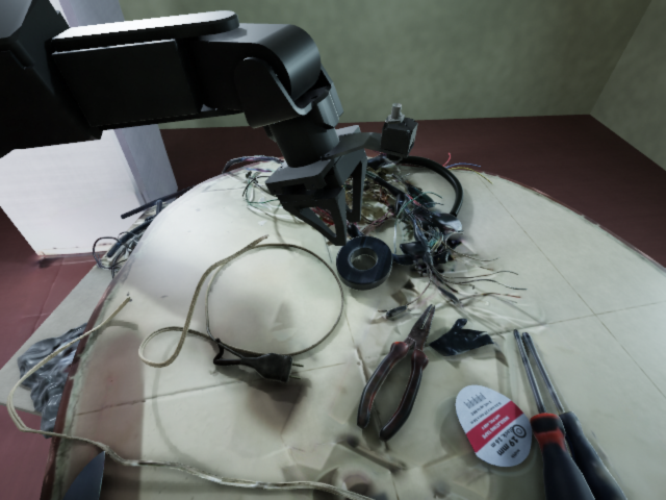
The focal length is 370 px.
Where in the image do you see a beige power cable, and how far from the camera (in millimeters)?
(184, 333), 332 millimeters

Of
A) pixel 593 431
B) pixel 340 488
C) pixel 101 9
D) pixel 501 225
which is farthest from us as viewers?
pixel 101 9

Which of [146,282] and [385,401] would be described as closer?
[385,401]

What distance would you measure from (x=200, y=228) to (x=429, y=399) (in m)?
0.38

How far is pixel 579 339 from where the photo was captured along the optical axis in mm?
422

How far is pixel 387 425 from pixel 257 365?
13.8 cm

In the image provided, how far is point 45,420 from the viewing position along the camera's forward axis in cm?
60.8

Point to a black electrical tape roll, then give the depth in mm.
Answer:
(350, 272), 456 mm

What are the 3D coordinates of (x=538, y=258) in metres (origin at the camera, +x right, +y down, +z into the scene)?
(0.285, 0.012, 0.511)

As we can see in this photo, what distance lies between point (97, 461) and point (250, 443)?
0.12m

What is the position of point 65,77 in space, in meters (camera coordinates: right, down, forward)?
(-0.224, -0.144, 0.308)

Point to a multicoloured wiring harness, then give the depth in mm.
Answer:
(444, 227), 521 mm

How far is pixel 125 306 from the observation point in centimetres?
43.3

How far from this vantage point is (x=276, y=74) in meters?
0.29

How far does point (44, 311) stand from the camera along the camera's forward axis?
1725 millimetres

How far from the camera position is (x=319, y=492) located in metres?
0.31

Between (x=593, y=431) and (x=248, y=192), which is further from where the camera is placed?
(x=248, y=192)

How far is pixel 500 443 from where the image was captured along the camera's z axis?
1.102 feet

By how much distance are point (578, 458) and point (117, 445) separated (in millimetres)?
405

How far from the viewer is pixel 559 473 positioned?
0.30m
